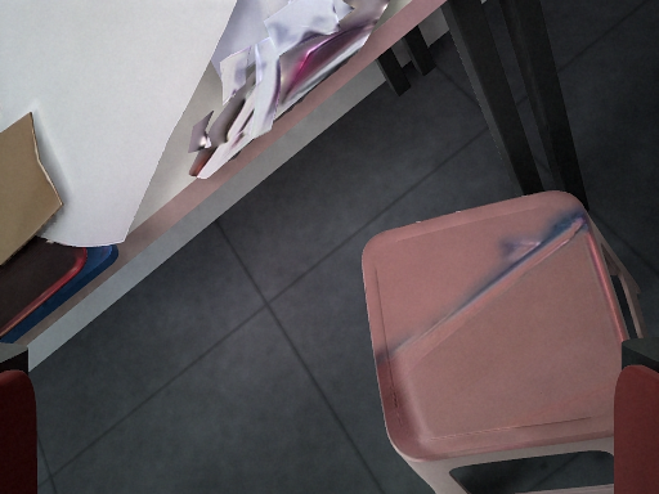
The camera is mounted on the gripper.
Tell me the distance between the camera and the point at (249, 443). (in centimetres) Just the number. 142
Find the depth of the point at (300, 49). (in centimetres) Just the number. 70
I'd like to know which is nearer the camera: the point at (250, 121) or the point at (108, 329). point at (250, 121)
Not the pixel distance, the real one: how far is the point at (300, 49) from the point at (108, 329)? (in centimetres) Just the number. 115
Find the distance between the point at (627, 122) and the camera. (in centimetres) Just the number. 137
